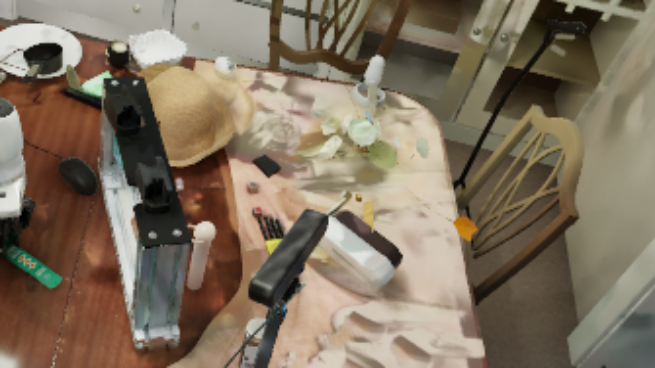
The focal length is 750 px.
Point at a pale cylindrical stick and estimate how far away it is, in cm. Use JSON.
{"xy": [204, 231], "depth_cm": 134.3}
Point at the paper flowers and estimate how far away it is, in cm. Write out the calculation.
Pixel: (380, 151)
Edges: (365, 111), (379, 168)
Apparent size = sqrt((379 - 365)^2 + (168 - 111)^2) = 59 px
Actual size ≈ 13.7 cm
Distance = focal length * actual size / apparent size = 750 * 13.7 / 59 = 174.2 cm
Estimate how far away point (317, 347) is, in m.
1.421
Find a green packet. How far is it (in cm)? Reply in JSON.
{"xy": [24, 259], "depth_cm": 144.3}
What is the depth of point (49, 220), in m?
1.533
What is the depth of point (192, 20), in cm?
302.9
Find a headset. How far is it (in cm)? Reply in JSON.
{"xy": [345, 239], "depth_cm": 149.0}
